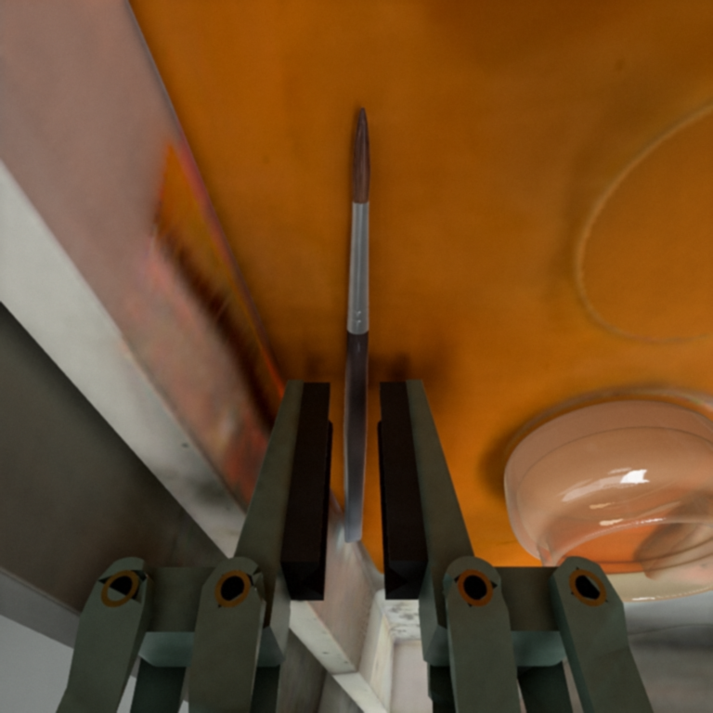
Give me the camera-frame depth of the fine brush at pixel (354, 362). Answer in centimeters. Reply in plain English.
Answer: The distance between the camera and the fine brush at pixel (354, 362) comes out to 12.4 centimetres.
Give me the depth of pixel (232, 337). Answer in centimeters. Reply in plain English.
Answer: The distance between the camera and pixel (232, 337) comes out to 10.9 centimetres.
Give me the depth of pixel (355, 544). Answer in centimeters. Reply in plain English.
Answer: The distance between the camera and pixel (355, 544) comes out to 22.3 centimetres.
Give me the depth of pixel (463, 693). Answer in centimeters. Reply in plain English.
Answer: The distance between the camera and pixel (463, 693) comes out to 6.2 centimetres.
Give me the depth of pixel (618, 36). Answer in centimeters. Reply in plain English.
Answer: The distance between the camera and pixel (618, 36) comes out to 7.6 centimetres.
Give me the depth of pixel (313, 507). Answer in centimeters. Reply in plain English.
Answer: The distance between the camera and pixel (313, 507) comes out to 8.9 centimetres.
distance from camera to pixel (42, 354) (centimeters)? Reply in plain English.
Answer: Along the camera's viewing axis, pixel (42, 354) is 7.9 centimetres out.
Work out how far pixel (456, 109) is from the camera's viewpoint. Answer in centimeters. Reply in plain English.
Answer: The image puts pixel (456, 109) at a depth of 8.5 centimetres.
